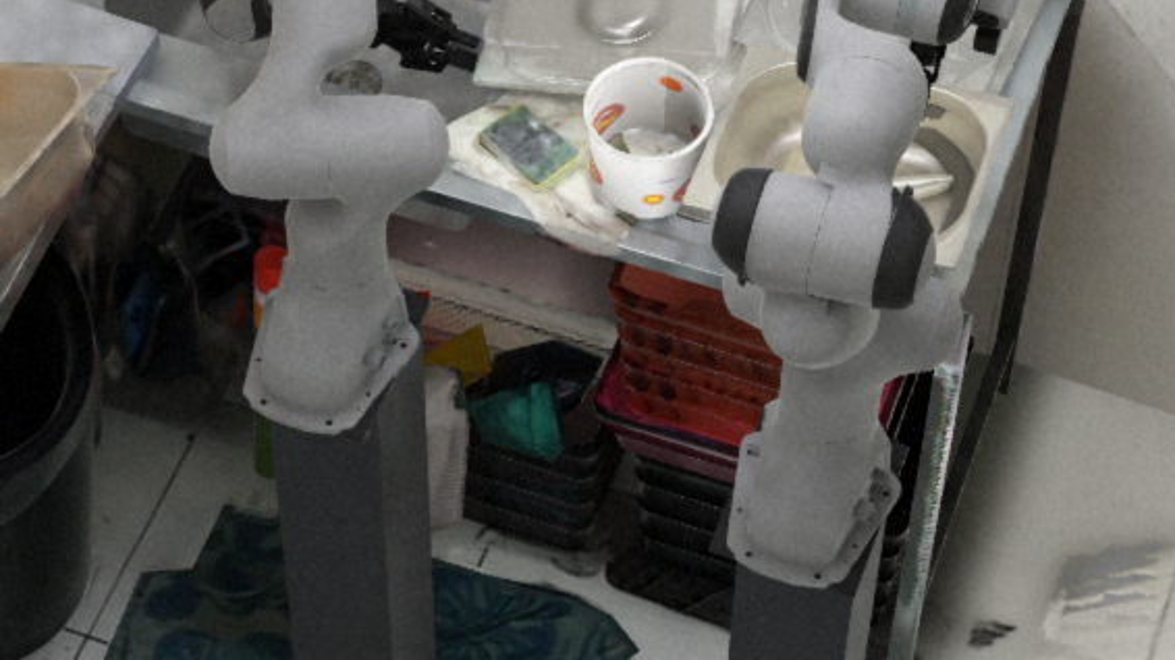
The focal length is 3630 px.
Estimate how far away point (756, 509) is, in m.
3.97
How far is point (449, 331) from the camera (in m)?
5.24
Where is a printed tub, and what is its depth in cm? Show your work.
Pixel: (661, 113)
Edges: (648, 58), (648, 217)
Size in pixels = 217 - 58 = 159 px
Actual size: about 18.8 cm
Distance = focal length * actual size / size in pixels = 3630 * 18.8 / 159 = 429.2 cm
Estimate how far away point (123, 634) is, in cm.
492.8
